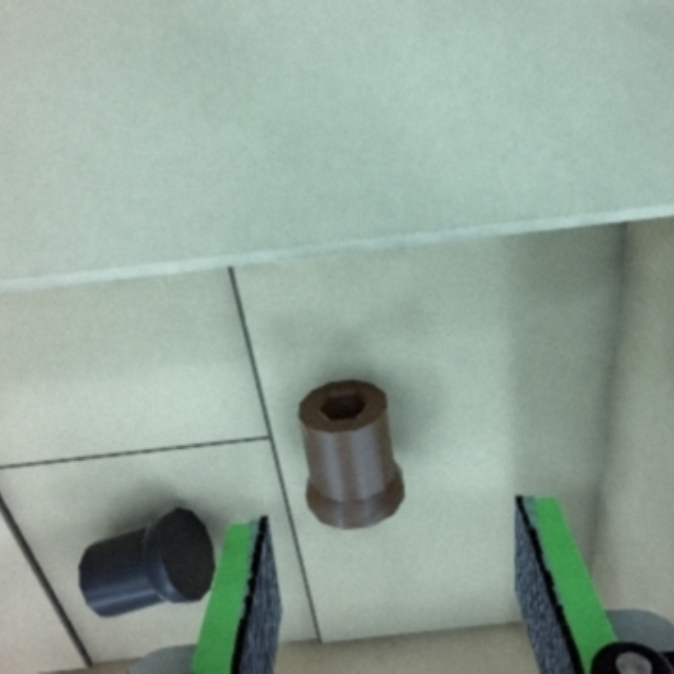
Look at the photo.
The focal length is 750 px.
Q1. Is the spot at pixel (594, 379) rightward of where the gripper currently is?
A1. yes

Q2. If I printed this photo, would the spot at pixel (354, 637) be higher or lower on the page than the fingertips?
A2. lower

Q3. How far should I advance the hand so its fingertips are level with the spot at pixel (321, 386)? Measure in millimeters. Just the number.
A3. 94

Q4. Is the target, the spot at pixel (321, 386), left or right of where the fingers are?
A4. left

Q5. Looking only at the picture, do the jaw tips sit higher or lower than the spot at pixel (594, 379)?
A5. lower

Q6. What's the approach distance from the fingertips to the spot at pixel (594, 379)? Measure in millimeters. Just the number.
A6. 100

